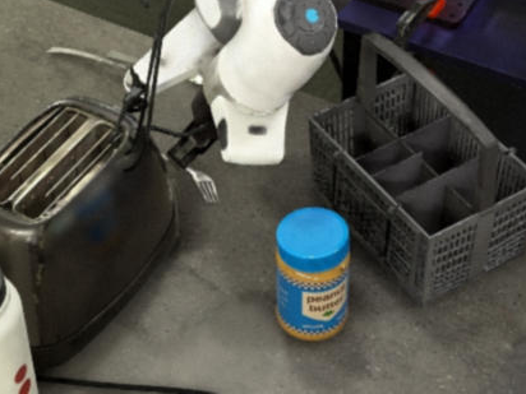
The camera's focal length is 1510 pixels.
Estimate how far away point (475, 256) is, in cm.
158.9
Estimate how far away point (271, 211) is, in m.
1.718
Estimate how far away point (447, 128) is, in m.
1.676
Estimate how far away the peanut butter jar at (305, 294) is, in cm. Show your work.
Actual size ≈ 7.3 cm
Edge pixels: (277, 294), (348, 295)
Apparent size = √((348 - 277)² + (295 - 294)²) = 71 px
Distance = focal length × actual size / apparent size = 1510 × 7.3 / 71 = 155.3 cm
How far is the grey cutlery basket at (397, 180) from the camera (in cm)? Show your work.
Actual size ≈ 24.6 cm
Edge pixels: (346, 99), (503, 265)
Apparent size = √((503 - 346)² + (265 - 99)²) = 228 px
Distance = focal length × actual size / apparent size = 1510 × 24.6 / 228 = 162.9 cm
